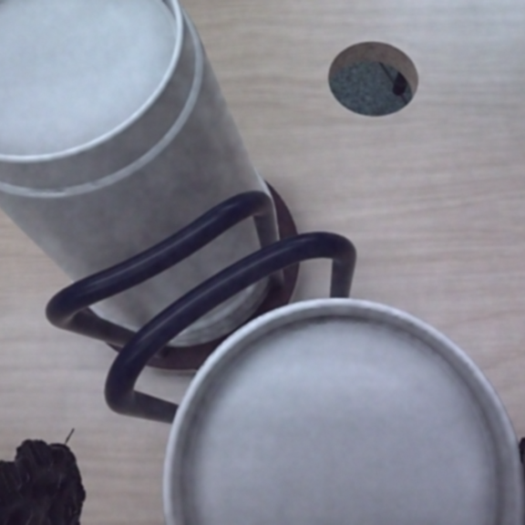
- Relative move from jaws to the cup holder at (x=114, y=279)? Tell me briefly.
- It's 1.6 in left, 0.8 in up and 1.5 in forward.
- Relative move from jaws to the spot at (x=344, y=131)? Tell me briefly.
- It's 1.1 in right, 1.5 in up and 8.5 in forward.
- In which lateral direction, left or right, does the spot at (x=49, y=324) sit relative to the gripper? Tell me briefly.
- Left, as far as I can tell.
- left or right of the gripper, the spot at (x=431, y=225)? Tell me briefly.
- The spot at (x=431, y=225)? right.
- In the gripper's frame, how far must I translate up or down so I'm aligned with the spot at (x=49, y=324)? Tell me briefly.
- You'd move 1.9 in down.
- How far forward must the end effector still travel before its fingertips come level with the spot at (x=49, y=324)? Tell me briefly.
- 6.0 in or so.
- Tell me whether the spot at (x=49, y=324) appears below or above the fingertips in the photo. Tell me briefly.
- The spot at (x=49, y=324) appears above the fingertips in the photo.
